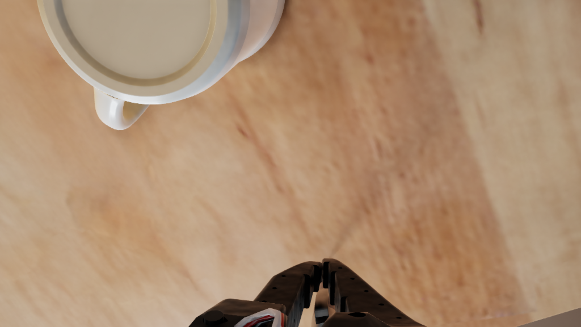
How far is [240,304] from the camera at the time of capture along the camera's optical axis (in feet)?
0.432

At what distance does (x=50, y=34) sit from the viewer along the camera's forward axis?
0.527ft

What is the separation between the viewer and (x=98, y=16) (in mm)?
157

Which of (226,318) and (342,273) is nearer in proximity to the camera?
(226,318)

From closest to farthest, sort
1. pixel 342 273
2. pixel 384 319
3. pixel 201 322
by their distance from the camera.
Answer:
pixel 201 322 → pixel 384 319 → pixel 342 273

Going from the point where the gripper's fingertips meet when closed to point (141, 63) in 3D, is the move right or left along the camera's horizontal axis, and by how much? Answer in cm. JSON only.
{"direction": "left", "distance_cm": 4.7}

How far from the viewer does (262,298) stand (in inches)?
6.21

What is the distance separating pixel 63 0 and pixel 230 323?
11.5 cm

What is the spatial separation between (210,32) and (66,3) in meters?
0.048

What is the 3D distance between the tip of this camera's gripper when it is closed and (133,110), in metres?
0.109

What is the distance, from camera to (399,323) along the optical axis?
139 mm

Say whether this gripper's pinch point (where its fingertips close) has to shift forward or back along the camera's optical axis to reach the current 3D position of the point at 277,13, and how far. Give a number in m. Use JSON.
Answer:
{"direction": "forward", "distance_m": 0.035}

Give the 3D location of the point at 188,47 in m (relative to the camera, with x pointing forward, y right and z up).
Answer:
(0.158, -0.033, 0.038)

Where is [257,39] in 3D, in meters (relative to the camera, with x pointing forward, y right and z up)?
(0.208, -0.014, 0.053)

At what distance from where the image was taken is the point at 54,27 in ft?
0.519

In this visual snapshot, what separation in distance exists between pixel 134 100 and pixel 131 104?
7.9 centimetres

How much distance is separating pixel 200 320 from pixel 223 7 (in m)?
0.094

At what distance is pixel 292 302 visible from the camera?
156mm

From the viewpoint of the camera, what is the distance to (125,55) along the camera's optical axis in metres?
0.161

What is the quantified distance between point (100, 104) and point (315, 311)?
0.115m

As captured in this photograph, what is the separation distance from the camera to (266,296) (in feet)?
0.522

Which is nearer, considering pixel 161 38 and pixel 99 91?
pixel 161 38

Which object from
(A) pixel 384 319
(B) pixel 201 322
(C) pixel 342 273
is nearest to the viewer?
(B) pixel 201 322

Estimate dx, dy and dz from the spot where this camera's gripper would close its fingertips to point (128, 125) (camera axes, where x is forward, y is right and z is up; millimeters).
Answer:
(31, -74, 59)

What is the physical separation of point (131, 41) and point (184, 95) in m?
0.024

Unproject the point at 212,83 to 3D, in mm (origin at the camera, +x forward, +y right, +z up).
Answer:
(169, -27, 28)

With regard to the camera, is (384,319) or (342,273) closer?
(384,319)
